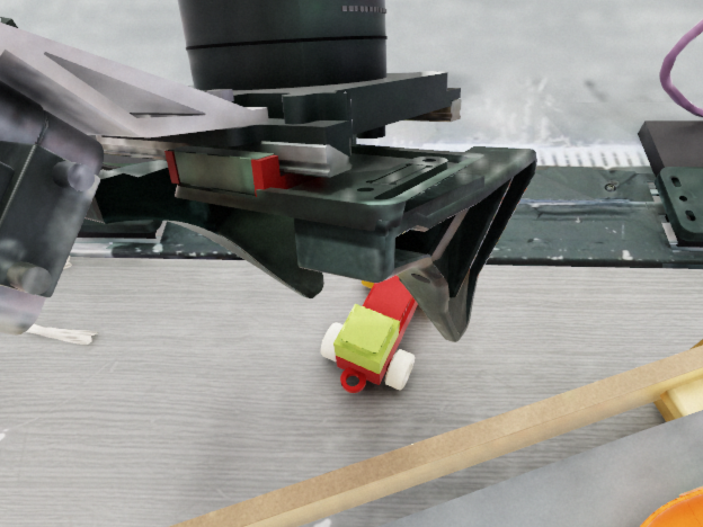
the depth at the spot at pixel x=448, y=153? Tell me briefly.
Its depth is about 125 mm.
I need to know: is the spot at pixel x=330, y=126 nearer the camera than the spot at pixel x=630, y=494 is? (yes/no)
Yes
Tell me the distance from the viewpoint to the spot at pixel x=310, y=502. Tell me briefly.
I'd say 196 mm.
Which has the larger depth value, the spot at pixel x=686, y=300 or the spot at pixel x=630, y=518? Tell me briefly.
Farther: the spot at pixel x=686, y=300
How far off is the spot at pixel x=125, y=269 from whoever took this picture? Tell me briefly.
Estimated at 395 mm.
Checking: how far is the spot at pixel x=630, y=518 from the spot at pixel x=310, y=502? Tell me briefly.
Approximately 143 mm.
